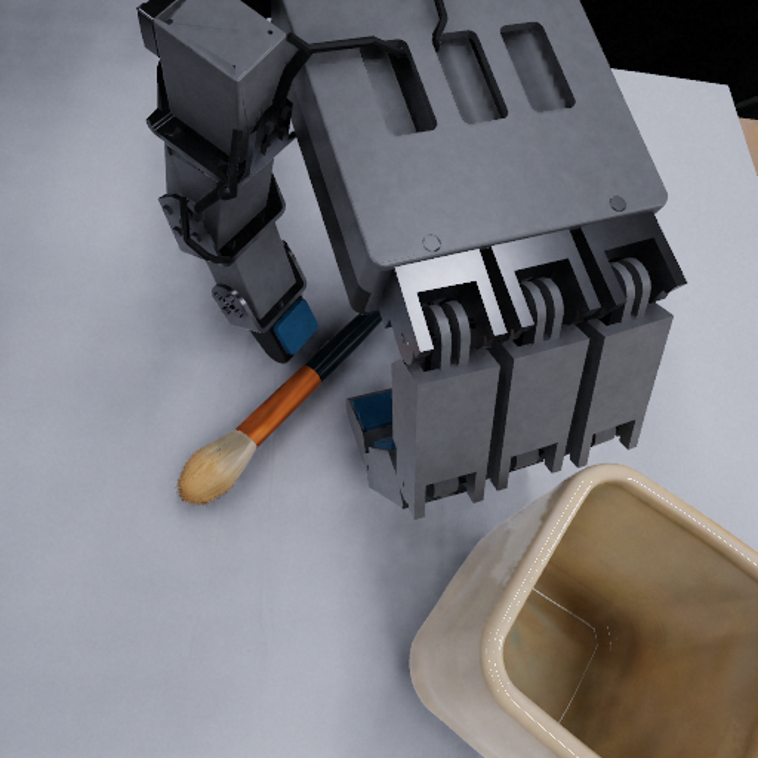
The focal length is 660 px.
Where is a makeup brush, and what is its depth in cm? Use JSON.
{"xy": [209, 473], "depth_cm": 27.2}
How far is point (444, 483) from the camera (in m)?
0.23
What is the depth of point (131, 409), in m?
0.30
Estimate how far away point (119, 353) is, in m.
0.31
